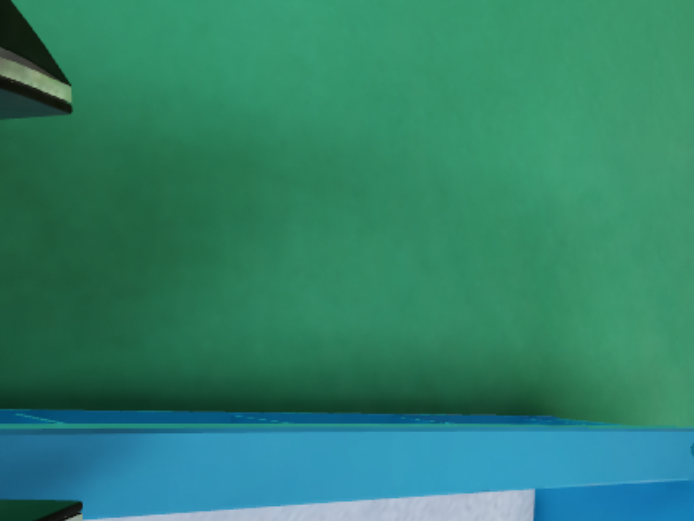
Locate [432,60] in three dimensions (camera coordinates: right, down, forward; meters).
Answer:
(0.038, -0.088, 0.416)

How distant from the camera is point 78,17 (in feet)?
1.055

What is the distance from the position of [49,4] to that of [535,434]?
21.0 cm

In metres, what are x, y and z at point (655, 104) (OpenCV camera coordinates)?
(0.175, -0.088, 0.517)

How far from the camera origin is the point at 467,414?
1.369 ft

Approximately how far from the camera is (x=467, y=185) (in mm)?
425

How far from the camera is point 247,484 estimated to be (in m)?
0.233

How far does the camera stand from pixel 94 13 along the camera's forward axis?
1.066ft

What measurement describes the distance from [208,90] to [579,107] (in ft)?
0.700

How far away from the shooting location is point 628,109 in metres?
0.501

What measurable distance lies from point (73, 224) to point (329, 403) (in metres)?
0.121

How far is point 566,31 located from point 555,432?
24.6 cm

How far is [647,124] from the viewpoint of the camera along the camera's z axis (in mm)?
512

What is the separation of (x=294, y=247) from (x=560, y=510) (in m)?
0.177

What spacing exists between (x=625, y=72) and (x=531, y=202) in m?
0.109

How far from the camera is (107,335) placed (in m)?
0.320

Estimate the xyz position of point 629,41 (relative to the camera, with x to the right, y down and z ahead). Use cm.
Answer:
(15.5, -12.0, 50.5)

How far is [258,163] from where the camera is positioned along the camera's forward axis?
1.179 feet
